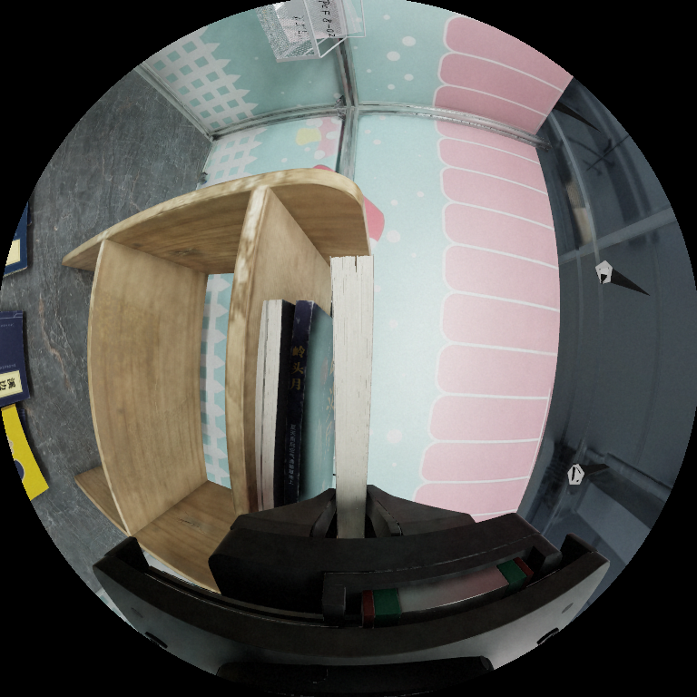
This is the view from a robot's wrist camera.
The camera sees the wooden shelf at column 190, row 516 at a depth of 25.0 cm.
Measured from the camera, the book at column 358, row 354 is 7.4 cm away.
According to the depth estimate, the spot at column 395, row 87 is 33.4 cm from the camera.
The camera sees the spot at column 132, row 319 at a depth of 21.0 cm.
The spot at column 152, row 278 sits 23.2 cm from the camera.
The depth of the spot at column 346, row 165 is 42.3 cm.
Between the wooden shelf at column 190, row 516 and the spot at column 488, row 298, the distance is 67.4 cm.
